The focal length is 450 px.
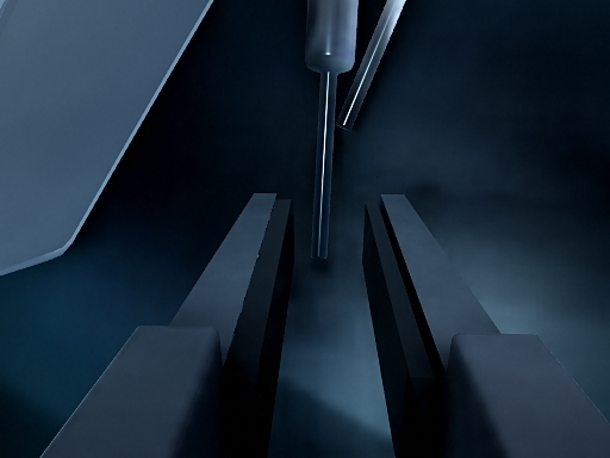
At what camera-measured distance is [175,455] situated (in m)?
0.025

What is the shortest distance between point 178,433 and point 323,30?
3.21 inches

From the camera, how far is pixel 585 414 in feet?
0.089

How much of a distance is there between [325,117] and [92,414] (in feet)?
0.249

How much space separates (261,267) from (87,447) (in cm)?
3.1

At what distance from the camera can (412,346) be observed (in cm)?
4.1

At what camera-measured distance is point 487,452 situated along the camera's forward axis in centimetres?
2.7

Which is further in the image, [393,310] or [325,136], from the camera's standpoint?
[325,136]

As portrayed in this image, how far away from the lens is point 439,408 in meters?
0.038

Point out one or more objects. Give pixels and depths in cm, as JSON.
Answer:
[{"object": "metallic cylinder", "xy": [322, 28], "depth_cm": 8.9}]

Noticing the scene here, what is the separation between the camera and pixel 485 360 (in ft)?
0.104

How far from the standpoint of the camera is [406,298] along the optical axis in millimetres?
48

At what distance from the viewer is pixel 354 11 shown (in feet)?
0.296

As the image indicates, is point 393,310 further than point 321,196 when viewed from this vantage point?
No

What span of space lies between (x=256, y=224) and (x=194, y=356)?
35 millimetres

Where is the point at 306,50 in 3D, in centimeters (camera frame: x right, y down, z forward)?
(0.0, -3.7, 9.2)

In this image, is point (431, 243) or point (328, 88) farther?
point (328, 88)

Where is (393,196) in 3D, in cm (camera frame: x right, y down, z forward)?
(1.5, -0.6, 7.8)
